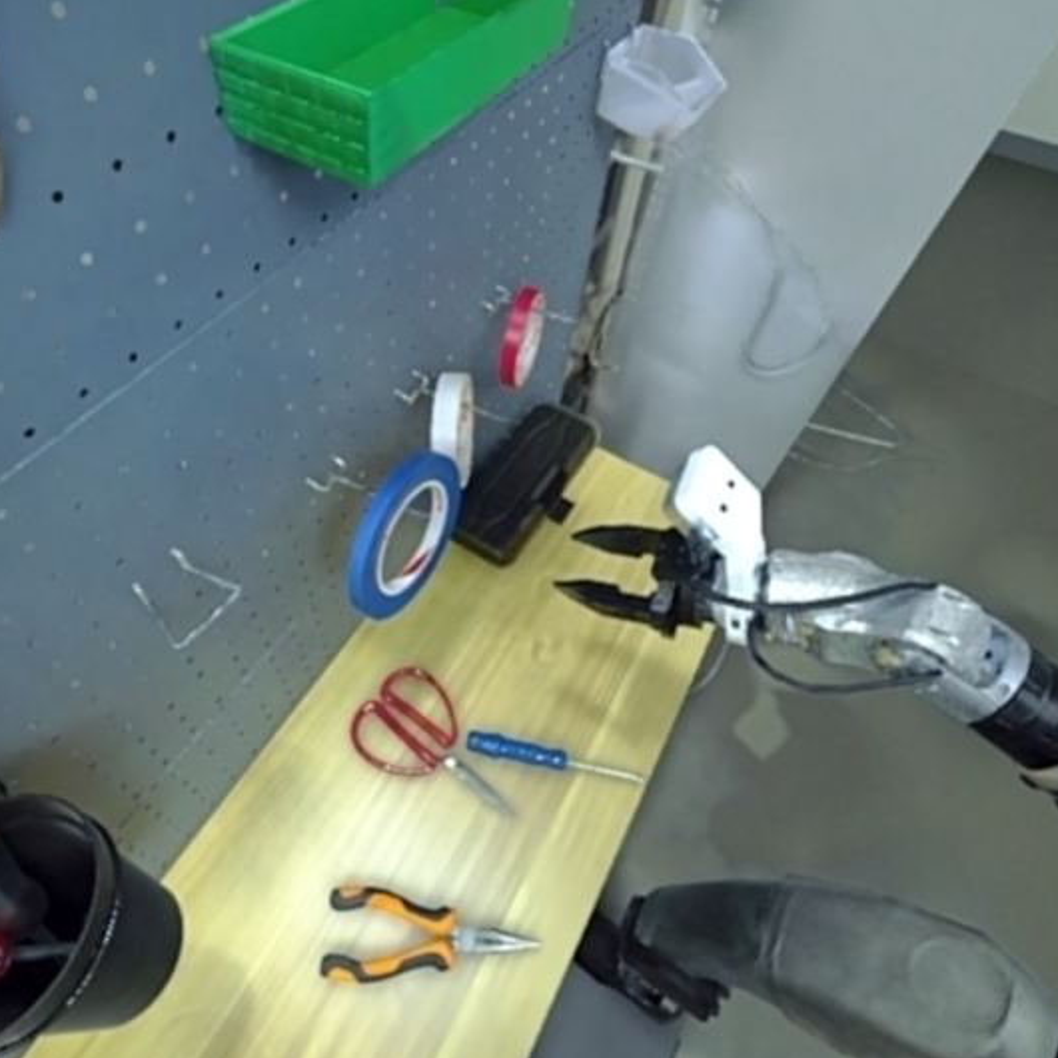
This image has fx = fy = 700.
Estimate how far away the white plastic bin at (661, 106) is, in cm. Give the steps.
True span ≈ 10.0 cm
Edge pixels: (603, 69), (714, 101)
Span in pixels = sqrt((714 - 603)^2 + (101 - 69)^2) = 116 px
Depth = focal length * true span / span in pixels = 700 * 10.0 / 116 = 60.3 cm
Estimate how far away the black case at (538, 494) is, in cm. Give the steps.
True span ≈ 11.0 cm
Edge pixels: (489, 455), (566, 516)
Span in pixels = sqrt((566 - 489)^2 + (516 - 455)^2) = 98 px
Depth = focal length * true span / span in pixels = 700 * 11.0 / 98 = 78.6 cm
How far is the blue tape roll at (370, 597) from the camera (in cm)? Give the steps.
True span ≈ 11.6 cm
Edge pixels: (364, 614), (443, 455)
Span in pixels = sqrt((443 - 364)^2 + (614 - 455)^2) = 178 px
Depth = focal length * true span / span in pixels = 700 * 11.6 / 178 = 45.6 cm
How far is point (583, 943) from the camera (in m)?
0.979
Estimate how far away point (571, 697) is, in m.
0.653
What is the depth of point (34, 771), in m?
0.359
